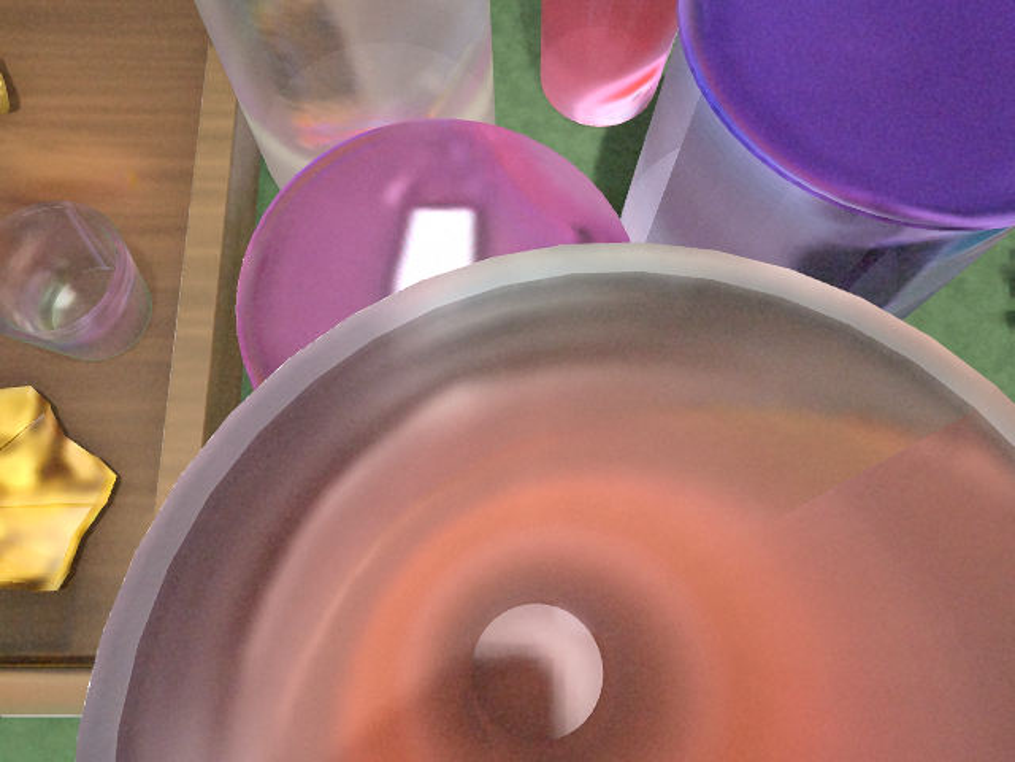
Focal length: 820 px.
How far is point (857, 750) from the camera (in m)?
0.103
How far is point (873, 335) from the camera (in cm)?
7.3
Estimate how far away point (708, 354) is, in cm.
8.6
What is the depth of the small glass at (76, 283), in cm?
34.9
